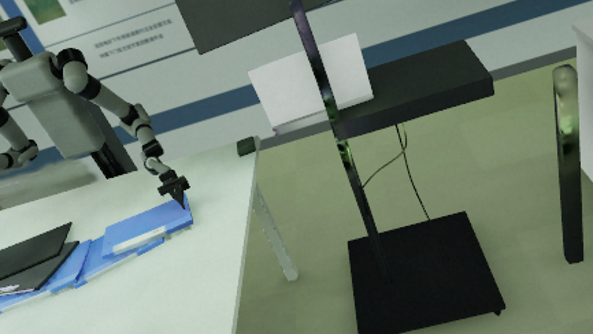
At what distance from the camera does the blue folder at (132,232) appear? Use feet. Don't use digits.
six feet

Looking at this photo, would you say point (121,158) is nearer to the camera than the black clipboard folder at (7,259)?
nope

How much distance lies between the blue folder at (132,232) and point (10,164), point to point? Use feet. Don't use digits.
two feet

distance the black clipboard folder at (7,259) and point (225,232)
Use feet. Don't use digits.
three feet

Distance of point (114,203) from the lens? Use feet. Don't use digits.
seven feet

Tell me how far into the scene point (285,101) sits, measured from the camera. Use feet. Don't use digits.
six feet

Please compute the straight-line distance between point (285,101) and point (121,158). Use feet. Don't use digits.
three feet

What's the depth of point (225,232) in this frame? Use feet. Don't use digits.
six feet

